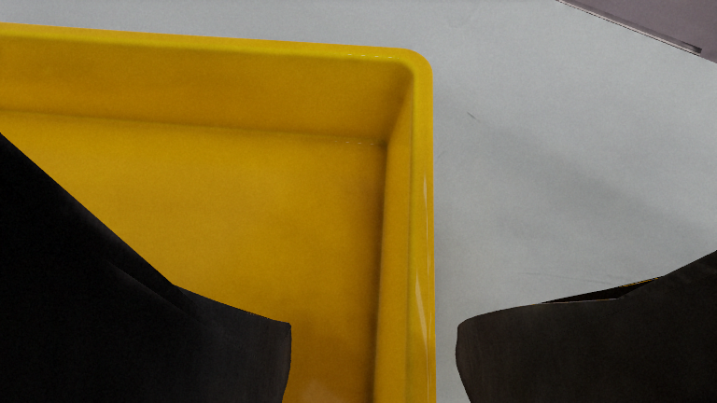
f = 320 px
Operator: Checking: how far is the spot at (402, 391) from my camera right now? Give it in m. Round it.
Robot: 0.11
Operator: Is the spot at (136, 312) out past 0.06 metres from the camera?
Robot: no
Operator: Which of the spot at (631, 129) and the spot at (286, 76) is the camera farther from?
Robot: spot at (631, 129)
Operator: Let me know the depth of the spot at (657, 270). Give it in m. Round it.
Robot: 0.19
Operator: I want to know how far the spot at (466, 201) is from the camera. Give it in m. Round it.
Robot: 0.21
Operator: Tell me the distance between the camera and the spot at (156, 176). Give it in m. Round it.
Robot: 0.21
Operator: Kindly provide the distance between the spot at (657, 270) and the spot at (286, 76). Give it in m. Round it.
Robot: 0.25
